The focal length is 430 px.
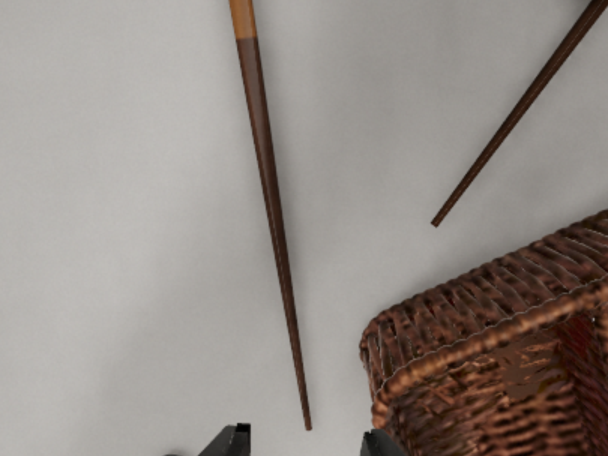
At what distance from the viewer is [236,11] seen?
154mm

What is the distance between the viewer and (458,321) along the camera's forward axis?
0.525 feet

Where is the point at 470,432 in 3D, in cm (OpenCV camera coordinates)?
(8.7, 10.7, 20.7)

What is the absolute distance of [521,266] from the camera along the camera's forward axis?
0.173 meters

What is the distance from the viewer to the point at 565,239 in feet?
0.575

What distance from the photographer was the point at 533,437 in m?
0.209

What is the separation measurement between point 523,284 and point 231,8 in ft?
0.460

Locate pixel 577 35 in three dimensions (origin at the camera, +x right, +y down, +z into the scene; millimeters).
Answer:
(95, -65, 159)

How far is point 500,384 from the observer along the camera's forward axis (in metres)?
0.199

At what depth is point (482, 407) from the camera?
0.202 meters

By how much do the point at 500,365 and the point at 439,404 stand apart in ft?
0.116

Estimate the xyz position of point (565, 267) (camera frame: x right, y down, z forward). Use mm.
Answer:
(99, 16, 159)

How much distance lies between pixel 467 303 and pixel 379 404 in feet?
0.177

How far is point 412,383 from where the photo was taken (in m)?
0.145

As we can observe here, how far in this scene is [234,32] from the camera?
0.156 metres
